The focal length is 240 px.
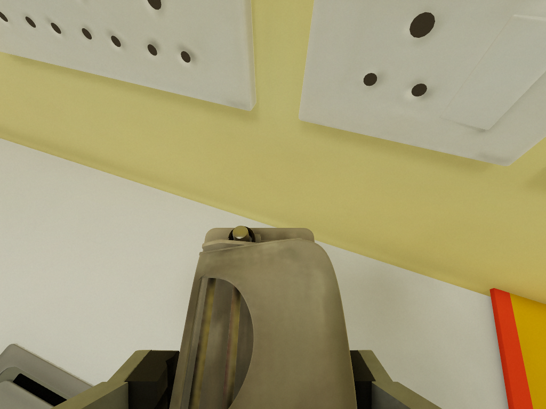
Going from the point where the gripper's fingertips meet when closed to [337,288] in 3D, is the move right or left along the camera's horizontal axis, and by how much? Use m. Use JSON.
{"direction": "right", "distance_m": 0.026}

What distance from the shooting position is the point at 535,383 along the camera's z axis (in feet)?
0.65

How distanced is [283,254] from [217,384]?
51 mm

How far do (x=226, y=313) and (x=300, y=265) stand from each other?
0.135 feet

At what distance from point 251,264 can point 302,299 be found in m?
0.02

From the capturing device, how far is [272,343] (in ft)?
0.22

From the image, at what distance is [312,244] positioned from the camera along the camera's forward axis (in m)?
0.08

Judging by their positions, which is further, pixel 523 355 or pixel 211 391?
pixel 523 355

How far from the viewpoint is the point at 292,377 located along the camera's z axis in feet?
0.20

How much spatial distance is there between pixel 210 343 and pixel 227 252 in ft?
0.11

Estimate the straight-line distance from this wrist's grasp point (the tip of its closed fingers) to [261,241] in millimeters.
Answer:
49

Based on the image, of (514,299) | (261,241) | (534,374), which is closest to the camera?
(261,241)

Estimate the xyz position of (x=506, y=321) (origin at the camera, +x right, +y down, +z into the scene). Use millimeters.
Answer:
(220, 110, 224)

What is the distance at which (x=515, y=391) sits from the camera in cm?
19.6

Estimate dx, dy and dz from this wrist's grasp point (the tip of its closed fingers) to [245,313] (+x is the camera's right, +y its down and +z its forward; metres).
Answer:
(-0.005, -0.016, 0.008)

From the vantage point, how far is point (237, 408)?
0.06 meters

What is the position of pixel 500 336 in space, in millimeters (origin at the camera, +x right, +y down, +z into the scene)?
(209, 122, 219)

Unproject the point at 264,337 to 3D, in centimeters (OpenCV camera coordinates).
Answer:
(-0.2, 3.8, 6.8)

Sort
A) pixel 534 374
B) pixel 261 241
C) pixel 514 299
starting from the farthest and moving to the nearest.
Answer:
1. pixel 514 299
2. pixel 534 374
3. pixel 261 241

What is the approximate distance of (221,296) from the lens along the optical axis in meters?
0.10

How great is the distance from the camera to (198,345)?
79 millimetres

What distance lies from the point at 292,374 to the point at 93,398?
52 millimetres

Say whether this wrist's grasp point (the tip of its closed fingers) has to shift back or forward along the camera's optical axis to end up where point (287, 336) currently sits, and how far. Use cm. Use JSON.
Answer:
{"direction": "back", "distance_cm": 2.1}

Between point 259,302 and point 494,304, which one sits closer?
point 259,302

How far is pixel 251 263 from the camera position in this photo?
3.27 inches

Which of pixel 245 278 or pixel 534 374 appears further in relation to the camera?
pixel 534 374
